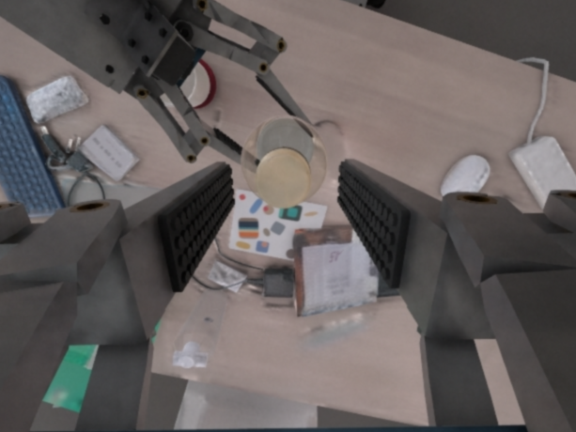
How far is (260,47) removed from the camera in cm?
20.7

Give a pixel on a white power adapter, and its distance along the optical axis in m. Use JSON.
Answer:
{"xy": [547, 168], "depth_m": 0.561}

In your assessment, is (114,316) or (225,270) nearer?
(114,316)

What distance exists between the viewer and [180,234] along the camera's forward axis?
0.067m

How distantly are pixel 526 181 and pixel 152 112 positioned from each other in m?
0.719

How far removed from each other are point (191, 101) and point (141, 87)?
0.308 m

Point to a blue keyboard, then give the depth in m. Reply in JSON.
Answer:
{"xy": [38, 189], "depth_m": 0.589}

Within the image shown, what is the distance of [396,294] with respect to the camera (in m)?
0.678

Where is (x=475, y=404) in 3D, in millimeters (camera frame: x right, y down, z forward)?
(29, 29, 40)

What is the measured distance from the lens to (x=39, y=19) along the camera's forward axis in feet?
0.470

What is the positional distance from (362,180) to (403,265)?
3.6 cm

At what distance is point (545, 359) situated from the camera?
16 millimetres

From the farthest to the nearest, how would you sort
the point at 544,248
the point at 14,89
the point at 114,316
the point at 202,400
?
the point at 202,400, the point at 14,89, the point at 114,316, the point at 544,248

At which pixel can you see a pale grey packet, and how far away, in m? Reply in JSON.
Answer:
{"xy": [51, 100], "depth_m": 0.537}

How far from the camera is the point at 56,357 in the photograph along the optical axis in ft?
0.071

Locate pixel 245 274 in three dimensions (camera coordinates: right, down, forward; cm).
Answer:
(-10.5, 14.8, 67.1)

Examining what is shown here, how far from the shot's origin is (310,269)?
2.050 feet

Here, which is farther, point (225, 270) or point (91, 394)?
point (225, 270)

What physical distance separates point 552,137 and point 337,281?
19.90 inches

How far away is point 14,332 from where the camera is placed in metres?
0.019
